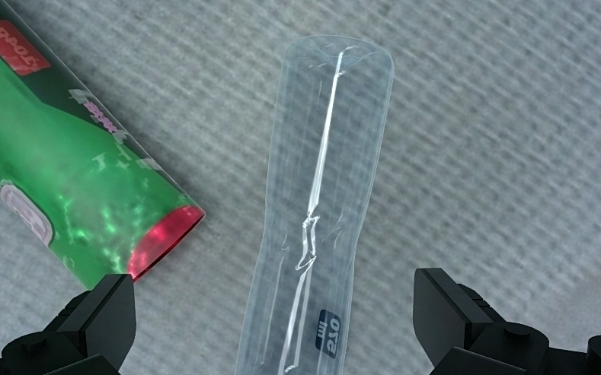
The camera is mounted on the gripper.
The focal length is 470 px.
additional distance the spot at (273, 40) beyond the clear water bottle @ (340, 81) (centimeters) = 5.4
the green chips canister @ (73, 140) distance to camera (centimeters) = 20.8
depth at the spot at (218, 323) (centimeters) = 28.2
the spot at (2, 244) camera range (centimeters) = 26.7
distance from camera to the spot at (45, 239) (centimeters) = 21.6
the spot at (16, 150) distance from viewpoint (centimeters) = 20.1
